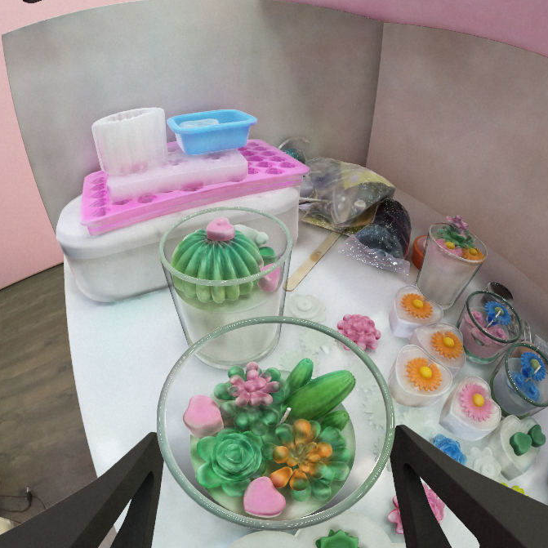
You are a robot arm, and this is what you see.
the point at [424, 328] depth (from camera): 8.8 in
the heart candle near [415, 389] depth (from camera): 7.2 in
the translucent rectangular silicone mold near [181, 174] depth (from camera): 9.1 in
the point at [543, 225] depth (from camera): 10.7 in
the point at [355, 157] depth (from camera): 19.0 in
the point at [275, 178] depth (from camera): 10.2 in
